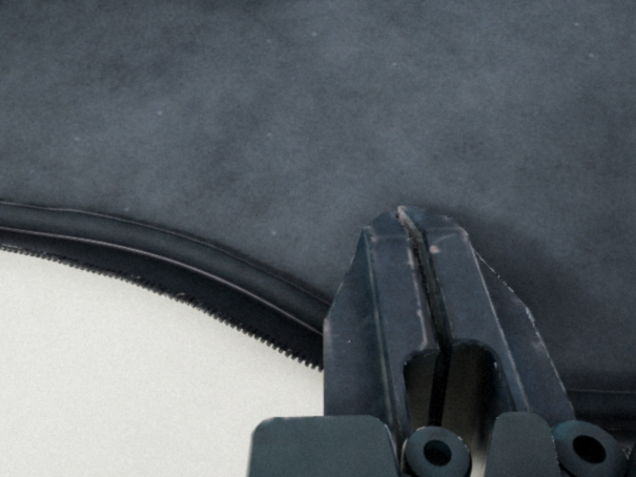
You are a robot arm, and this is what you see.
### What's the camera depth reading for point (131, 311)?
12.4 centimeters

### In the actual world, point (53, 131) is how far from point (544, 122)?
14.0 centimeters

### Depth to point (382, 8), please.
14.3 centimeters

